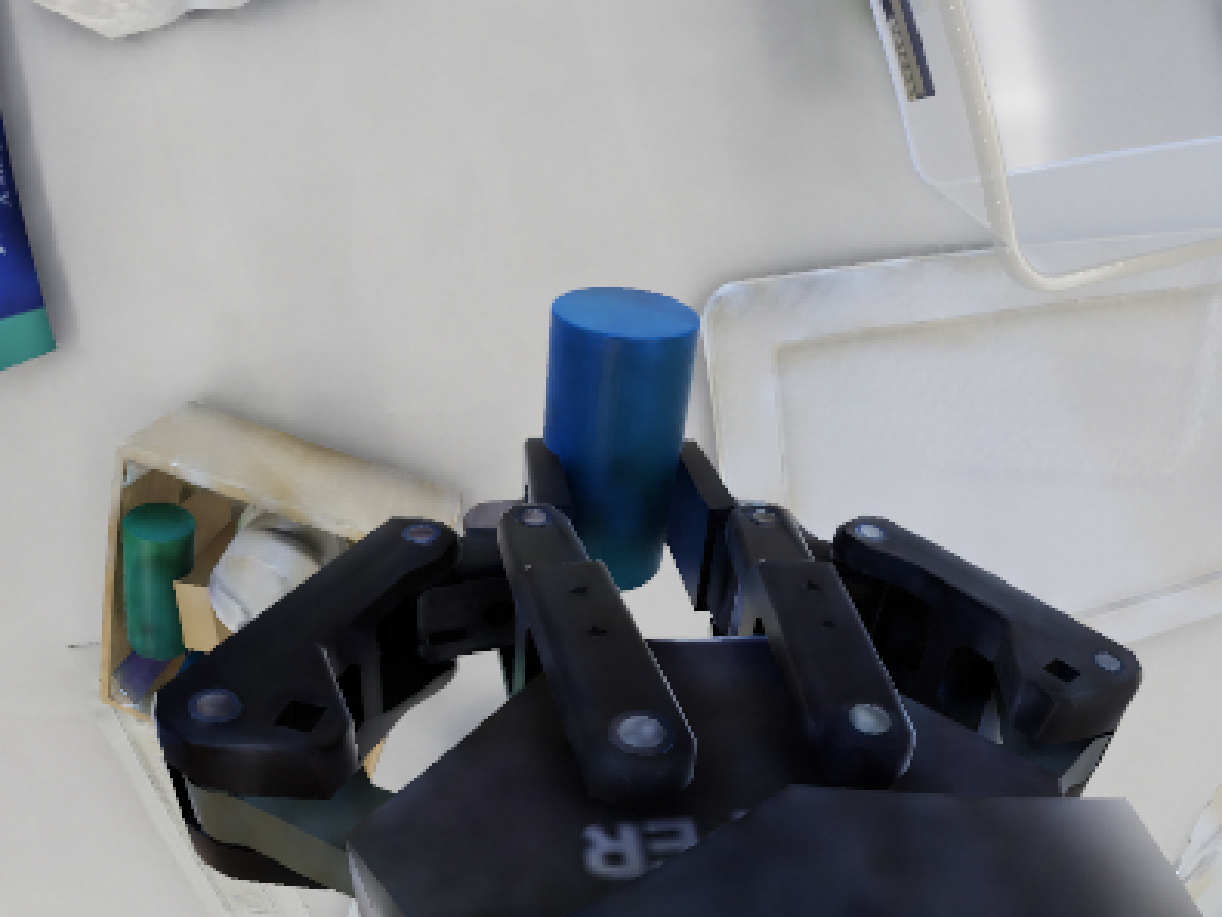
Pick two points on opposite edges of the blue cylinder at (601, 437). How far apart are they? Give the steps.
Physical span ≈ 2.8 cm
Endpoints: (543, 434), (681, 443)
Apparent span = √((681 − 543)² + (443 − 434)²) = 138 px
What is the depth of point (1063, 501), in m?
0.302
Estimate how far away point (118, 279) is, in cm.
32.1
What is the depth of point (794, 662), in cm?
8.8
